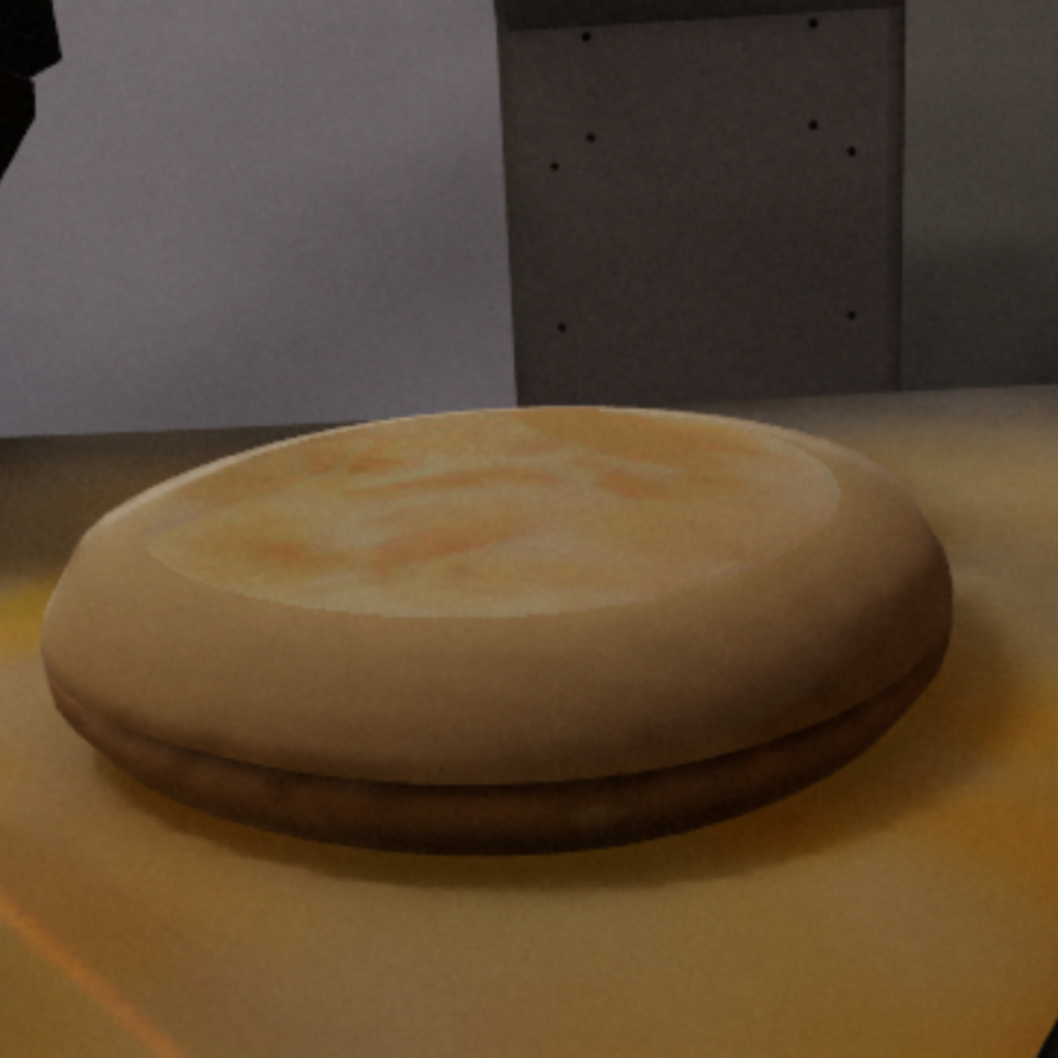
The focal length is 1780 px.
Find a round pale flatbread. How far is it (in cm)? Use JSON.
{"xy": [571, 677], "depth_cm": 18.1}
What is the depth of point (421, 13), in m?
1.90
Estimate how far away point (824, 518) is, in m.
0.21
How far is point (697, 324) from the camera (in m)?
0.84
